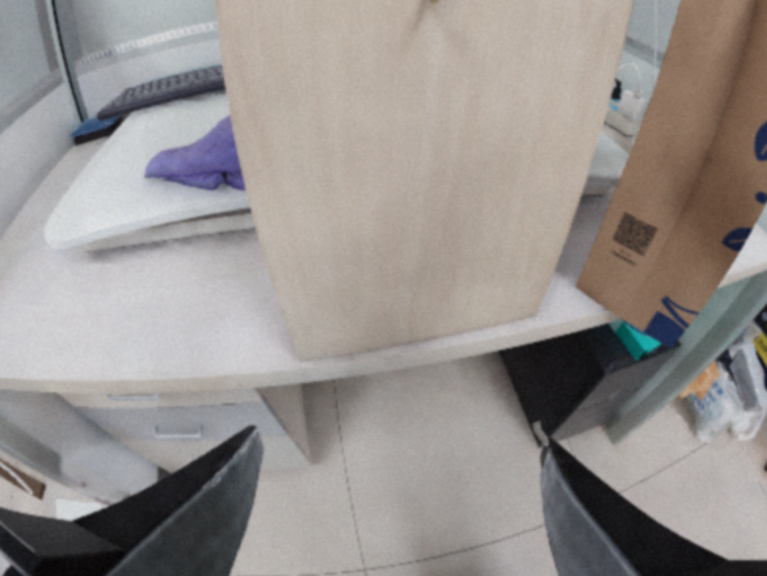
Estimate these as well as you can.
> Shift the hand to face the brown paper bag at (714, 176): how much over and up or down in millimetres?
right by 209, then up by 69
> Move the end effector until it points at the spot at (510, 32) — how far in each direction, sideways and vertical in millimetres?
right by 47, then up by 134
> what's the forward distance to the brown paper bag at (714, 176) from the fingertips along the gripper's axis
[millimetres]
146
> how much do i slide the jaws over and up or down so they're lined up on the spot at (428, 113)
[millimetres]
right by 9, then up by 94
> Would the hand remain short of the spot at (510, 32) following a 150 mm forward move along its axis? Write 1 for yes and 0 for no.
0
